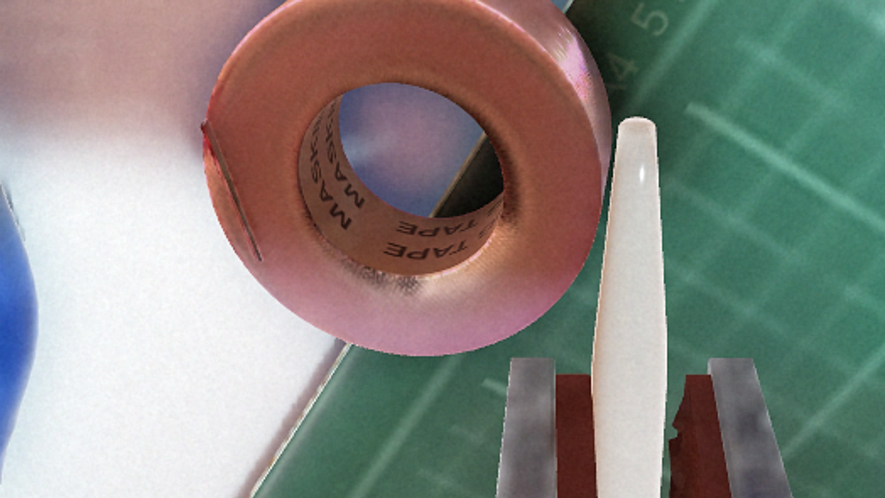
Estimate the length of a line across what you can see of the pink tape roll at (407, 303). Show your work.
Real size ≈ 4.6 cm
Edge pixels: (206, 178), (606, 178)
Size in the image = 606 − 206 = 400 px
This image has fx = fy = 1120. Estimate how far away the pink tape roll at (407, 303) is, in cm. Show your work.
Depth = focal length × real size / size in the image = 1120 × 4.6 / 400 = 12.9 cm
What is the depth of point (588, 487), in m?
0.083
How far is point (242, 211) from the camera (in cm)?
12.9
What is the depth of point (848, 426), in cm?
16.3
